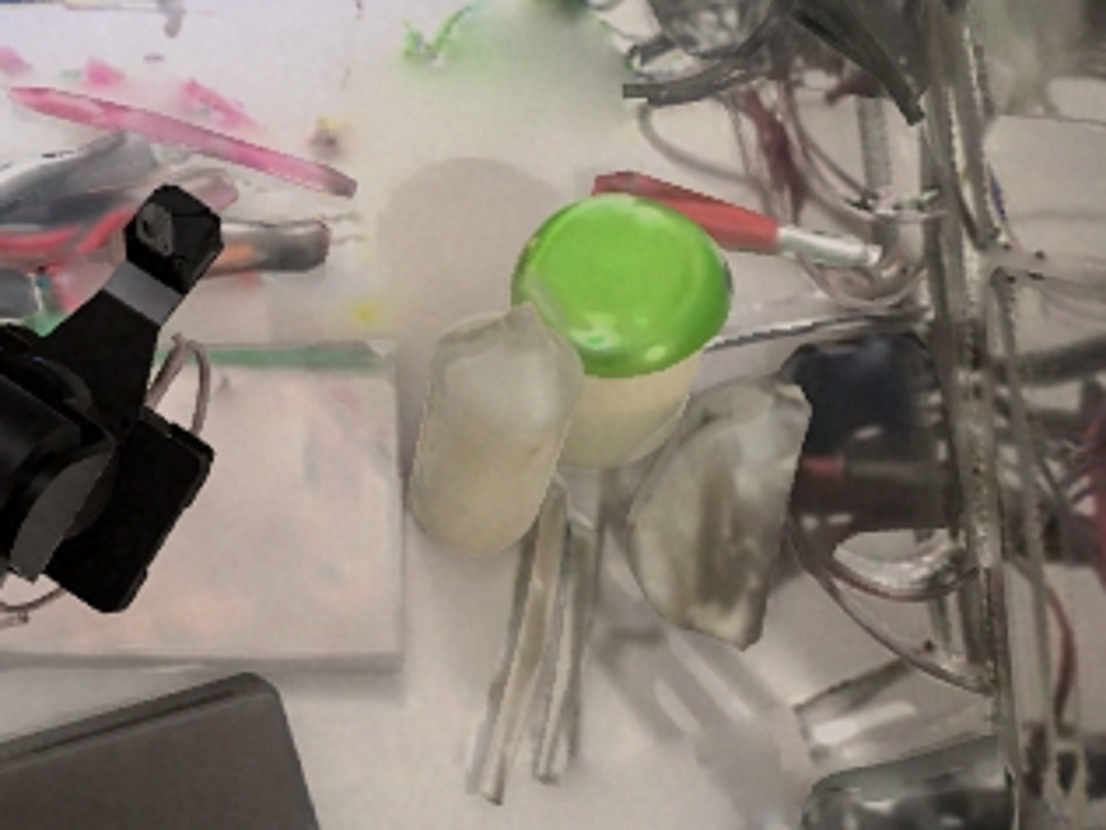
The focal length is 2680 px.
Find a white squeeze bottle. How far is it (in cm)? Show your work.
Position in the image: (467, 460)
Endpoints: (423, 415), (563, 440)
Size in pixels = sqrt((563 - 423)^2 + (440 - 415)^2) = 142 px
True size ≈ 5.9 cm
Depth = focal length * true size / size in pixels = 2680 * 5.9 / 142 = 111.4 cm
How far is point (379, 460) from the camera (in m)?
1.124
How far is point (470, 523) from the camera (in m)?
1.099
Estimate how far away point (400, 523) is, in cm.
111.3
